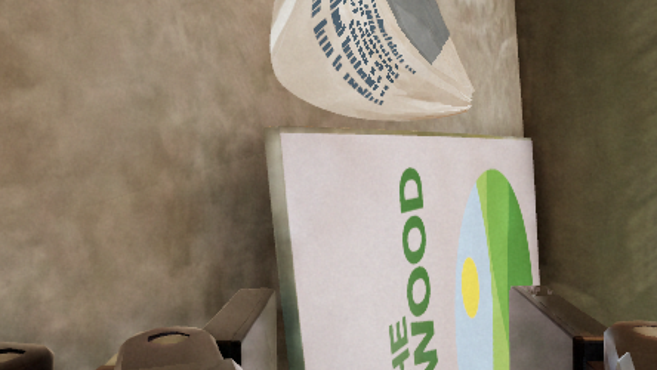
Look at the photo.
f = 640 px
<question>Left or right of the claw is pixel x=589, y=58?</question>
<answer>right</answer>
<question>Estimate the sideways and vertical offset of pixel x=392, y=128 from the gripper's line of sight. Give it in centimetres.</question>
<answer>0.5 right; 4.5 up</answer>
<question>Report the distance pixel x=392, y=128 lies ahead of the fingertips along the gripper's heading. Give it in centimetres. Digits only.</question>
<answer>8.0</answer>
<question>To point my fingers straight at pixel x=589, y=58, up or down in my image?</question>
<answer>up</answer>
<question>How much reach is still needed along the approach axis to get level with pixel x=589, y=58 (centimetres)? Digits only.</question>
<answer>17.4</answer>
